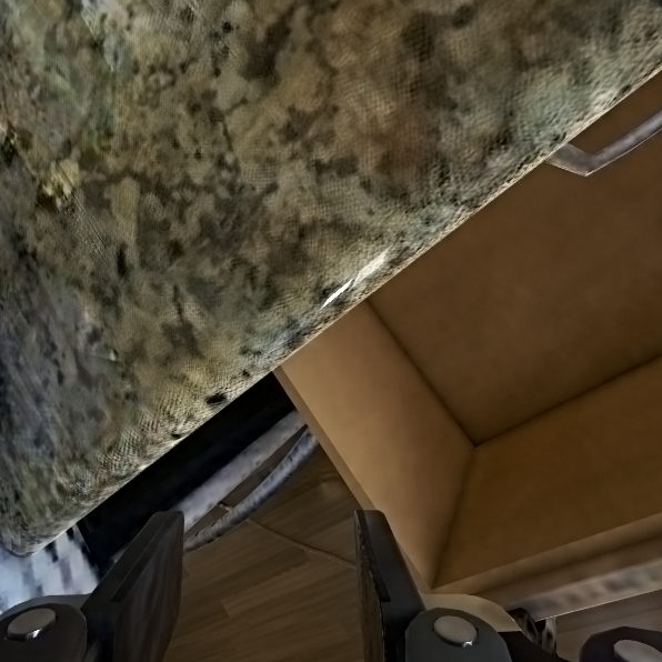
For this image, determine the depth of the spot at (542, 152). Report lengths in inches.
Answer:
About 4.3 inches
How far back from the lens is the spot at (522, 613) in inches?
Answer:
About 13.4 inches
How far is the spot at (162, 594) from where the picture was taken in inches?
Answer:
About 3.5 inches
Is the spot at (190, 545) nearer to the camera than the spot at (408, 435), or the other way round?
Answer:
The spot at (408, 435)
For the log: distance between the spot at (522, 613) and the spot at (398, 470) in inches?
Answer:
About 5.5 inches
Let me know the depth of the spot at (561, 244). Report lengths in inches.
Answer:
About 19.6 inches
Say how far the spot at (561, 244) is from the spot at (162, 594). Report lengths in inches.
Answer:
About 20.4 inches
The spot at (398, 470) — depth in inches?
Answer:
About 17.7 inches
